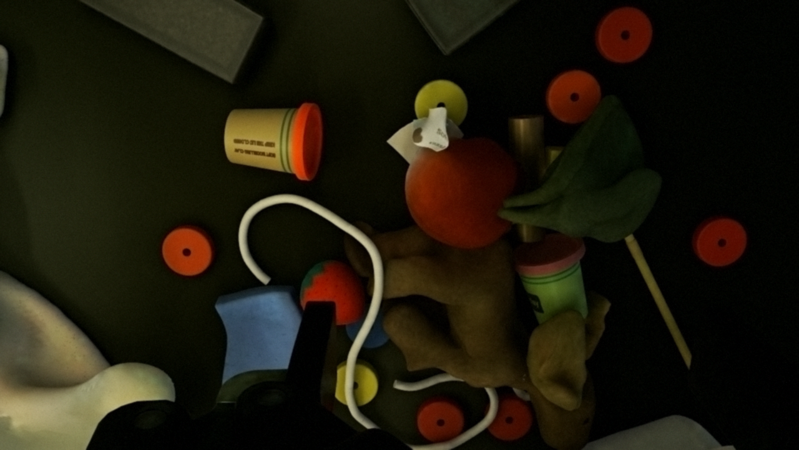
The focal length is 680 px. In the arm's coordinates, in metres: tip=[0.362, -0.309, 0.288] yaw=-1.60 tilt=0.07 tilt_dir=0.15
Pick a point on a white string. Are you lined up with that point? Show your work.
White string: at (361, 237)
Spot straight below the gripper: (442, 152)
Offset right in the image ≈ -0.052 m
Offset up in the image ≈ -0.063 m
Image right, in the arm's axes = (cos(yaw), sin(yaw)) = (cos(-1.60), sin(-1.60)) = (-0.029, -1.000)
Image up, in the arm's axes = (-sin(yaw), cos(yaw)) = (1.000, -0.029)
Move = offset right × image right + offset up × image up = -0.052 × (-0.029, -1.000) + (-0.063) × (1.000, -0.029) = (-0.061, 0.054) m
Target = tip + move = (0.362, -0.309) + (-0.061, 0.054) = (0.301, -0.255) m
Distance to move = √((-0.061)² + 0.054²) = 0.081 m
Lined up (within 0.02 m)? 0.081 ≥ 0.02, so no
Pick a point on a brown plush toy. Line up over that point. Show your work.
Brown plush toy: at (474, 302)
Spot straight below the gripper: (442, 152)
Offset right in the image ≈ 0.025 m
Offset up in the image ≈ -0.100 m
Image right, in the arm's axes = (cos(yaw), sin(yaw)) = (cos(-1.60), sin(-1.60)) = (-0.029, -1.000)
Image up, in the arm's axes = (-sin(yaw), cos(yaw)) = (1.000, -0.029)
Move = offset right × image right + offset up × image up = 0.025 × (-0.029, -1.000) + (-0.100) × (1.000, -0.029) = (-0.101, -0.022) m
Target = tip + move = (0.362, -0.309) + (-0.101, -0.022) = (0.261, -0.331) m
Distance to move = √((-0.101)² + (-0.022)²) = 0.103 m
Lined up to begin with (within 0.02 m)? 0.103 ≥ 0.02, so no
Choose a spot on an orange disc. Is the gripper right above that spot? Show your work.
Orange disc: at (179, 265)
Spot straight below the gripper: (442, 152)
Offset right in the image ≈ -0.189 m
Offset up in the image ≈ -0.093 m
Image right, in the arm's axes = (cos(yaw), sin(yaw)) = (cos(-1.60), sin(-1.60)) = (-0.029, -1.000)
Image up, in the arm's axes = (-sin(yaw), cos(yaw)) = (1.000, -0.029)
Move = offset right × image right + offset up × image up = -0.189 × (-0.029, -1.000) + (-0.093) × (1.000, -0.029) = (-0.088, 0.192) m
Target = tip + move = (0.362, -0.309) + (-0.088, 0.192) = (0.274, -0.117) m
Distance to move = √((-0.088)² + 0.192²) = 0.211 m
Lined up (within 0.02 m)? 0.211 ≥ 0.02, so no
